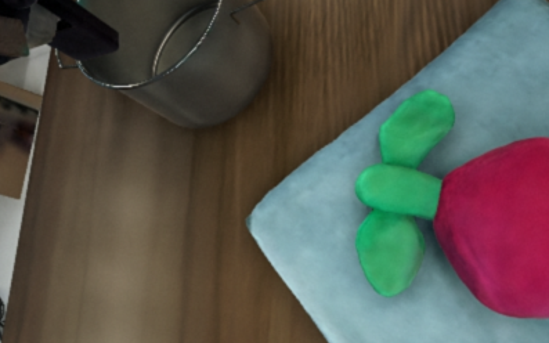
Pick the farther one: the point at x=40, y=318 or the point at x=447, y=67.
A: the point at x=40, y=318 B: the point at x=447, y=67
Answer: A: the point at x=40, y=318
Pick the farther one: the point at x=100, y=210 or the point at x=216, y=303.
A: the point at x=216, y=303 B: the point at x=100, y=210
Answer: B: the point at x=100, y=210
Pick the farther one: the point at x=353, y=274 or the point at x=90, y=205.
A: the point at x=90, y=205 B: the point at x=353, y=274
Answer: A: the point at x=90, y=205
Tell me the distance between the camera and the point at x=497, y=334.
A: 26cm B: 17cm
Answer: B: 17cm
Please give distance of the point at x=353, y=274 from the point at x=90, y=205.
A: 19cm B: 39cm C: 9cm
Answer: A: 19cm
How far is it from the point at x=40, y=318 over to the point at x=100, y=210?
A: 5cm B: 8cm
Answer: B: 8cm
Tell me how far it is between the point at x=497, y=334 and the point at x=447, y=67.
A: 21cm B: 12cm C: 6cm
Answer: B: 12cm
